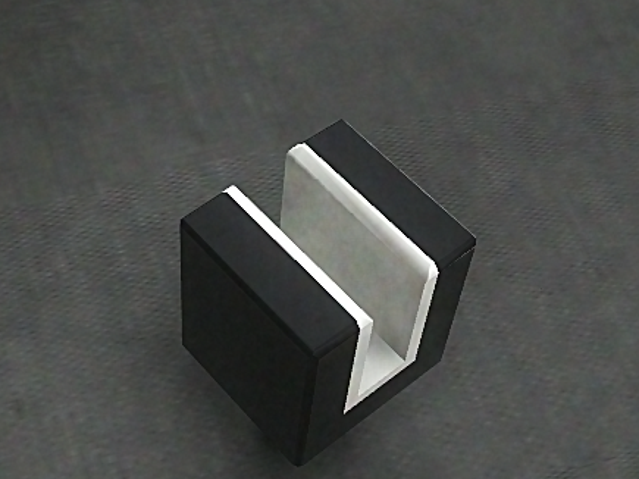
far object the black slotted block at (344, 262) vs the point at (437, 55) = the point at (437, 55)
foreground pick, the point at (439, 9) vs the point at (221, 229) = the point at (221, 229)
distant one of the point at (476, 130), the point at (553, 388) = the point at (476, 130)
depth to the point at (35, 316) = 20.2 cm
